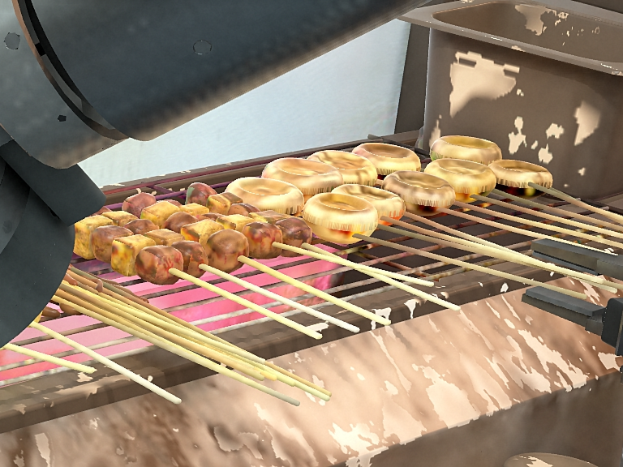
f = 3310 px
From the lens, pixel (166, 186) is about 203 centimetres away.
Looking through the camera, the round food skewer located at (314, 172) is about 198 centimetres away.
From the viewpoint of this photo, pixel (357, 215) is 189 centimetres away.
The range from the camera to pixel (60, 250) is 108 centimetres.
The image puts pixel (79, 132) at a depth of 101 centimetres.
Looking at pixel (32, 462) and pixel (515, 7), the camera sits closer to pixel (32, 462).
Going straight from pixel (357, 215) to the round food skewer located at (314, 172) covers 10 centimetres.
